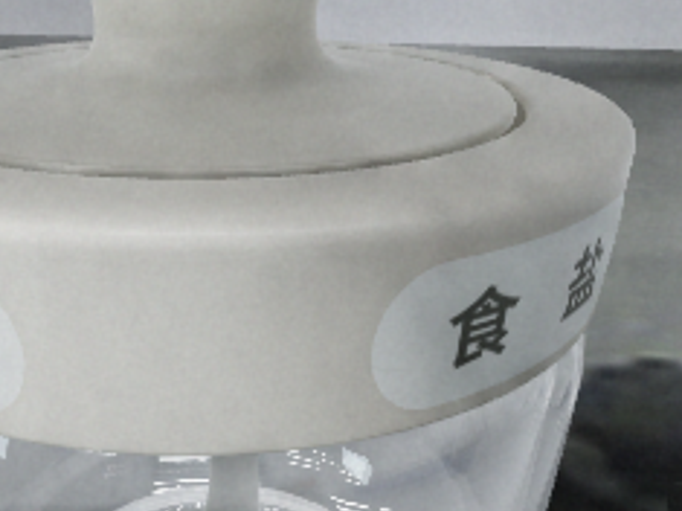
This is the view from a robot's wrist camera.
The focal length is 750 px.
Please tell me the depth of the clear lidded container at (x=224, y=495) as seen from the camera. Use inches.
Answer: Approx. 1.9 in.
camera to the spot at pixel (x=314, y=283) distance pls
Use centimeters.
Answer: Approx. 4.4 cm.
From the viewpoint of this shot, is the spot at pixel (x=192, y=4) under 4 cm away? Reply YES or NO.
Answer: NO.
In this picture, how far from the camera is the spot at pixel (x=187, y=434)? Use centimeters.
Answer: Approx. 4.6 cm.
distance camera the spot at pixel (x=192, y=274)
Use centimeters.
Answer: Approx. 4.2 cm.
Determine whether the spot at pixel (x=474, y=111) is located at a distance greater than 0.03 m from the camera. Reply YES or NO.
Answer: YES.
